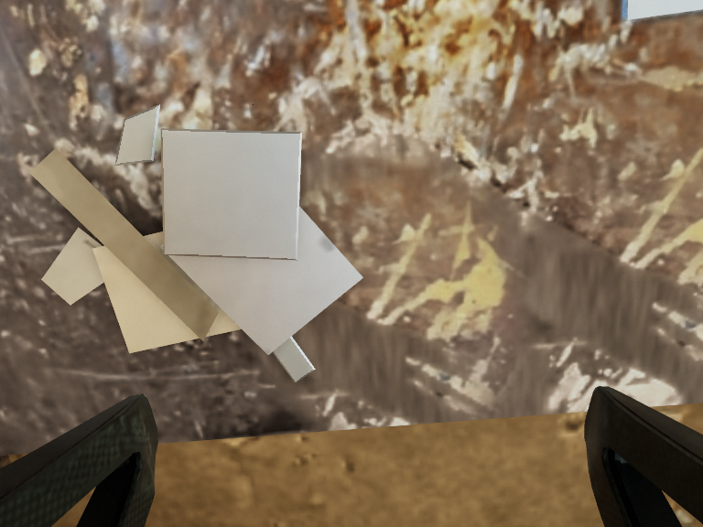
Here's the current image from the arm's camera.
Next, the distance between the short offcut @ (137, 134) and the long narrow offcut @ (155, 278).
=> 8.6 cm
I'd like to know the distance between the spot at pixel (90, 238) and the spot at pixel (144, 446).
=> 22.2 cm
Tell me the distance from the viewpoint to the spot at pixel (251, 206).
=> 25.9 cm
How far does the camera sit from the short offcut @ (137, 134)?
=> 25.6 cm
Please tell me the depth of the long narrow offcut @ (155, 278) as seen from the camera.
=> 27.4 cm
Tell me how far into the scene the spot at pixel (264, 213) sits, measured from the camera.
=> 26.1 cm
the depth at the spot at pixel (340, 267)?
=> 27.7 cm
Note to self: check how much farther the spot at pixel (250, 175) is from the camera than the spot at pixel (144, 446).
=> 16.1 cm
